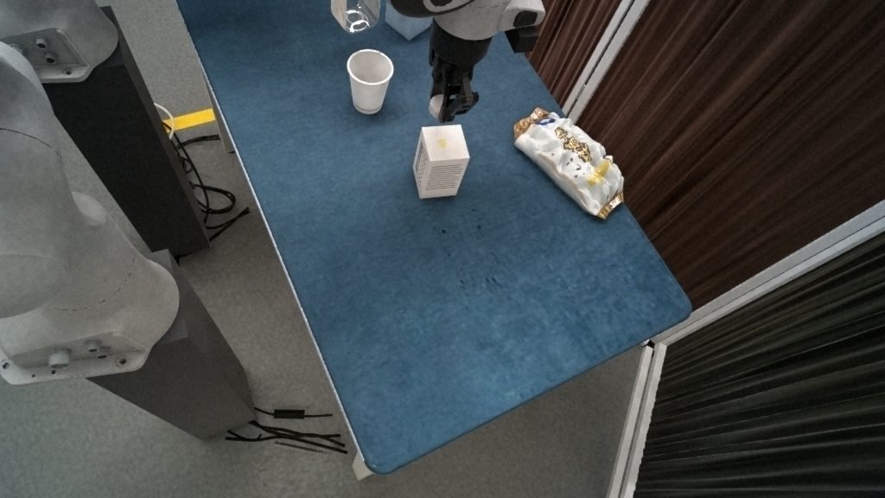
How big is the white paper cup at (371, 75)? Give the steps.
Real size ≈ 10.4 cm
Endpoints: (367, 49), (377, 111)
Size in the image = √((377 − 367)² + (111 − 49)²) = 63 px
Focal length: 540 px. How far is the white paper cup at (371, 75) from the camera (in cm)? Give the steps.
Depth = focal length × real size ÷ size in the image = 540 × 10.4 ÷ 63 = 89.1 cm
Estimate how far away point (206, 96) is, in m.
1.804
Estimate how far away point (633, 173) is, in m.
1.295
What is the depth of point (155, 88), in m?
1.782
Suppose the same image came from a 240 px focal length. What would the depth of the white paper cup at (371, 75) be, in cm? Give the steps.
Depth = focal length × real size ÷ size in the image = 240 × 10.4 ÷ 63 = 39.6 cm
